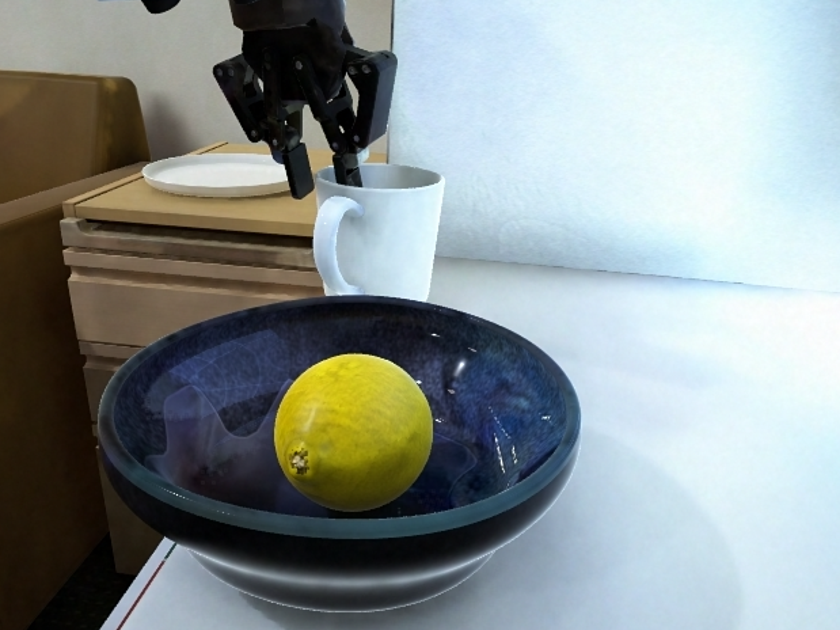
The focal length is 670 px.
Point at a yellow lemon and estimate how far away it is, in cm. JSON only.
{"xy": [345, 439], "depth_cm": 24.6}
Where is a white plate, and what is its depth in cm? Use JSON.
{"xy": [273, 174], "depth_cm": 111.8}
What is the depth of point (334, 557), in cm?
18.4
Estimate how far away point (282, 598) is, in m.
0.219
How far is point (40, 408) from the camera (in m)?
1.037
